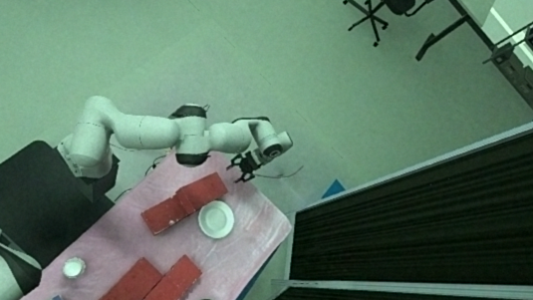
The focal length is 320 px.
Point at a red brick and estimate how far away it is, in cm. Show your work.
Position in the image: (191, 200)
Opposite edges: (195, 180), (208, 203)
Apparent size = sqrt((208 - 195)^2 + (203 - 180)^2) = 26 px
Real size ≈ 11.8 cm
Depth = focal length * real size / apparent size = 320 * 11.8 / 26 = 145.2 cm
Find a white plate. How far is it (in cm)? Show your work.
Position in the image: (217, 213)
Opposite edges: (203, 232), (228, 206)
Apparent size = sqrt((228 - 203)^2 + (232 - 206)^2) = 36 px
Real size ≈ 17.5 cm
Depth = focal length * real size / apparent size = 320 * 17.5 / 36 = 155.6 cm
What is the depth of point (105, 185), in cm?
154.9
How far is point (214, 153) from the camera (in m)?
1.639
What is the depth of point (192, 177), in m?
1.552
